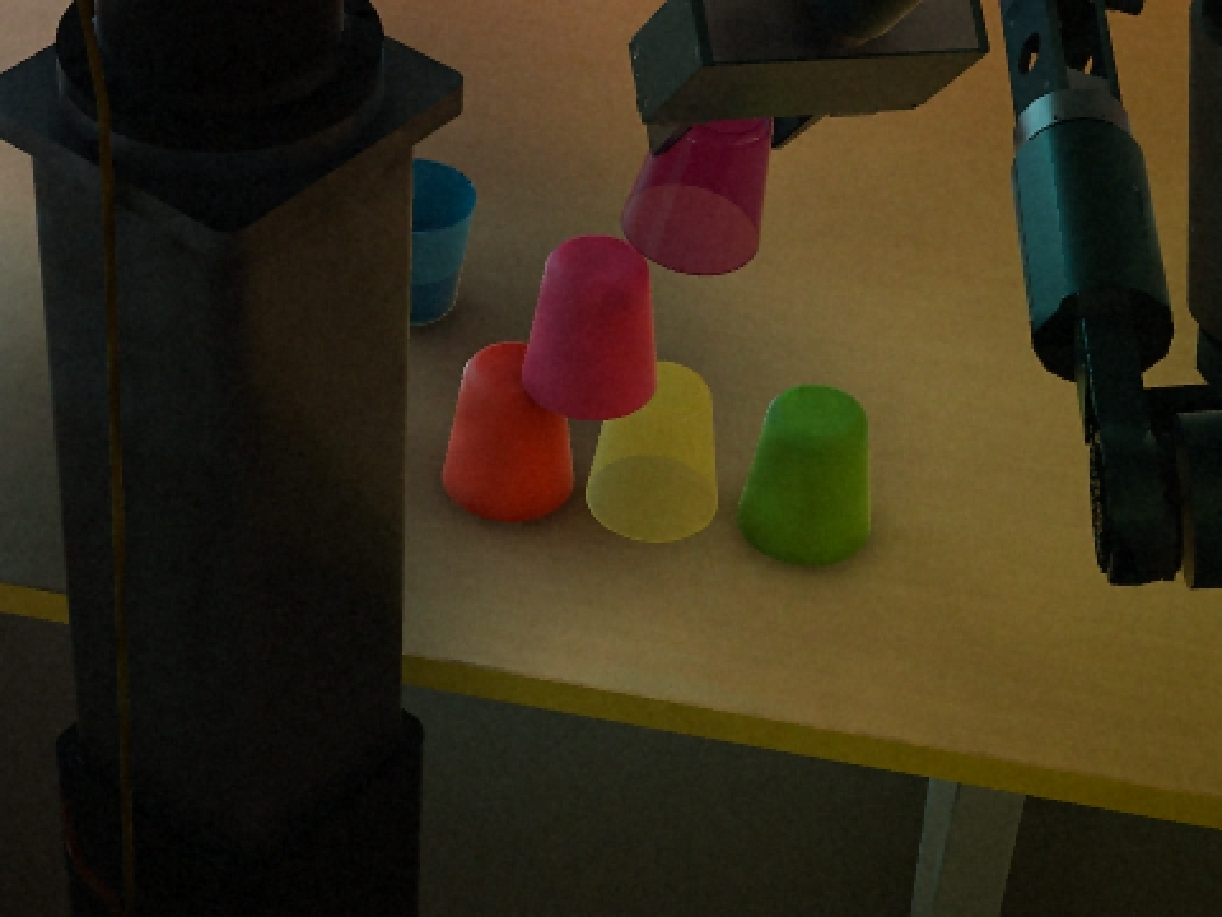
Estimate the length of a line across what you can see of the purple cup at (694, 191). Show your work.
Real span ≈ 7.1 cm
Edge pixels: (631, 184), (763, 200)
Span in pixels = √((763 − 631)² + (200 − 184)²) = 133 px
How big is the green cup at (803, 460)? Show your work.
Real span ≈ 10.2 cm
Edge pixels: (803, 385), (803, 564)
Span in pixels = 564 − 385 = 179 px
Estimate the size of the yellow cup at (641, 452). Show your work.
Real span ≈ 6.8 cm
Edge pixels: (595, 452), (715, 452)
Span in pixels = 715 − 595 = 120 px
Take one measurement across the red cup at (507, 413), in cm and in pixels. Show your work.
Real span ≈ 10.4 cm
Edge pixels: (507, 341), (507, 522)
Span in pixels = 522 − 341 = 181 px
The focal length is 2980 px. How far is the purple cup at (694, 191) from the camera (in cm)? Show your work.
Distance from the camera = focal length × real span ÷ span in pixels = 2980 × 7.1 ÷ 133 = 159.1 cm
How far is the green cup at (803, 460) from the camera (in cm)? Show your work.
Distance from the camera = focal length × real span ÷ span in pixels = 2980 × 10.2 ÷ 179 = 169.8 cm
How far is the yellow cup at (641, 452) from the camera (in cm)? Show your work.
Distance from the camera = focal length × real span ÷ span in pixels = 2980 × 6.8 ÷ 120 = 168.9 cm
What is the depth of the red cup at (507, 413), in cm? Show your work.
Distance from the camera = focal length × real span ÷ span in pixels = 2980 × 10.4 ÷ 181 = 171.2 cm
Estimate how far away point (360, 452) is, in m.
1.337
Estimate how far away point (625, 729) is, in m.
2.612
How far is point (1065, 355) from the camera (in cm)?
114.0
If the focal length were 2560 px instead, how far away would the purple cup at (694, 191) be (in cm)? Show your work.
Distance from the camera = focal length × real span ÷ span in pixels = 2560 × 7.1 ÷ 133 = 136.7 cm
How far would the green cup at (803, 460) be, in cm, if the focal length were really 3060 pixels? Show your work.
Distance from the camera = focal length × real span ÷ span in pixels = 3060 × 10.2 ÷ 179 = 174.4 cm
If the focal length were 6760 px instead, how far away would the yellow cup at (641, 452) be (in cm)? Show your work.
Distance from the camera = focal length × real span ÷ span in pixels = 6760 × 6.8 ÷ 120 = 383.1 cm
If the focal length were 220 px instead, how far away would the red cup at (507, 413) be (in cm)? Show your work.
Distance from the camera = focal length × real span ÷ span in pixels = 220 × 10.4 ÷ 181 = 12.6 cm
